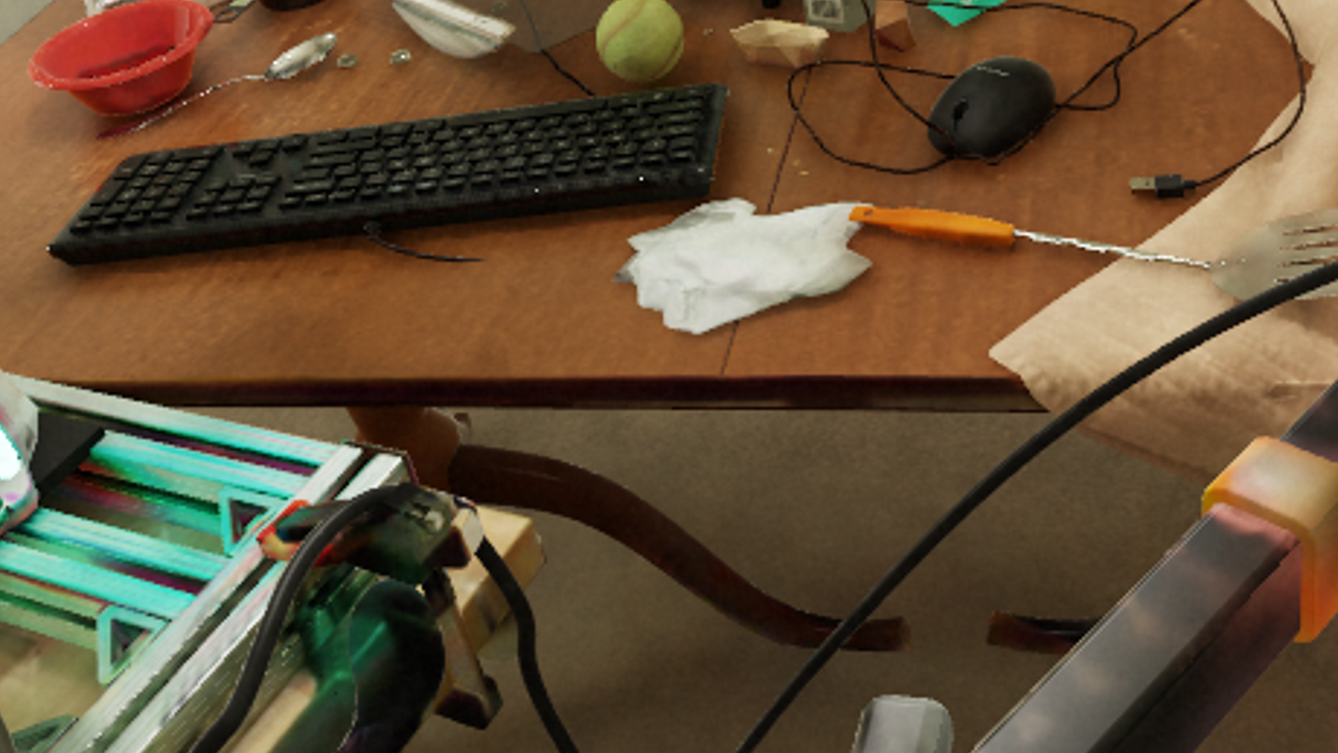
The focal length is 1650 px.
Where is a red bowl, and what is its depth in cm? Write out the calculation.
Location: (158, 65)
Edges: (46, 87), (209, 33)
Apparent size = √((209 - 46)² + (87 - 33)²) = 172 px
Physical size ≈ 12.6 cm
Distance = focal length · physical size / apparent size = 1650 · 12.6 / 172 = 120.9 cm
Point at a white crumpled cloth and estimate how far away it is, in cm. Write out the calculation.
Location: (702, 254)
Edges: (637, 288), (854, 221)
Apparent size = √((854 - 637)² + (288 - 221)²) = 227 px
Physical size ≈ 13.9 cm
Distance = focal length · physical size / apparent size = 1650 · 13.9 / 227 = 101.0 cm
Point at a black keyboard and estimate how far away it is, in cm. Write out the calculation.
Location: (641, 164)
Edges: (70, 219), (720, 139)
Apparent size = √((720 - 70)² + (219 - 139)²) = 655 px
Physical size ≈ 45.0 cm
Distance = focal length · physical size / apparent size = 1650 · 45.0 / 655 = 113.4 cm
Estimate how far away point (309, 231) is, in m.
1.086
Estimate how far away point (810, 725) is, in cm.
166.6
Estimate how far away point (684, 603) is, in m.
1.835
